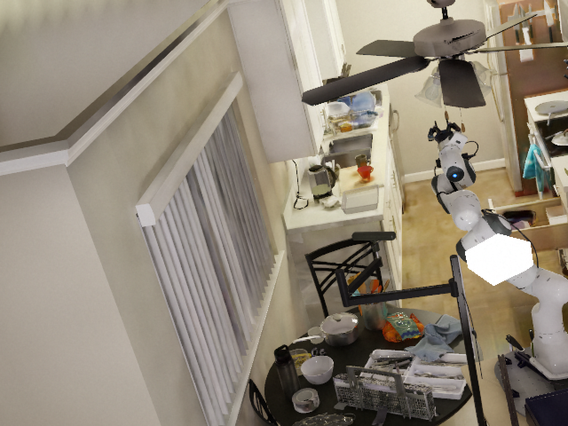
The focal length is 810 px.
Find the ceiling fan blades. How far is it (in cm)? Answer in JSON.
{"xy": [354, 84], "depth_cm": 329.4}
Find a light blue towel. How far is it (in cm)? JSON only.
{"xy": [431, 350], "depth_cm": 381.6}
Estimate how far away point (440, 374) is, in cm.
372.4
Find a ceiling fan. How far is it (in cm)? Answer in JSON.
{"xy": [446, 32], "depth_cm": 322.2}
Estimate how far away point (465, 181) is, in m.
3.194
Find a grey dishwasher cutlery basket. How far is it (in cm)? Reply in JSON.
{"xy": [410, 396], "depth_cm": 345.3}
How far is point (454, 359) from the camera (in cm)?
378.1
